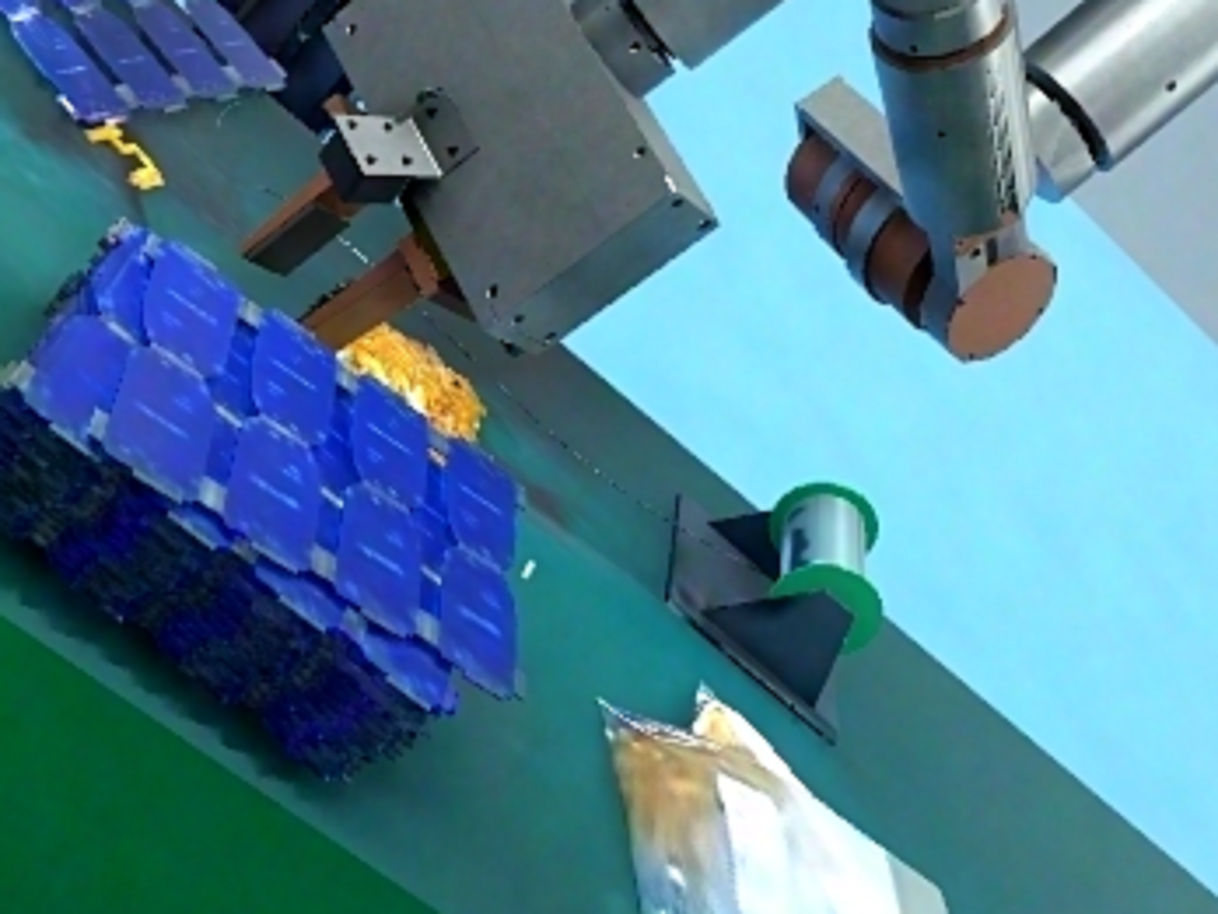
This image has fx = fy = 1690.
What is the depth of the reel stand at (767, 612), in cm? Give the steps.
True size ≈ 9.4 cm
Edges: (675, 612), (882, 612)
Size in the image = 882 - 675 = 207 px
Distance = focal length * true size / size in the image = 1690 * 9.4 / 207 = 76.7 cm
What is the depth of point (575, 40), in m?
0.582
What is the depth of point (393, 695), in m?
0.523
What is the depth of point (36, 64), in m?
0.676
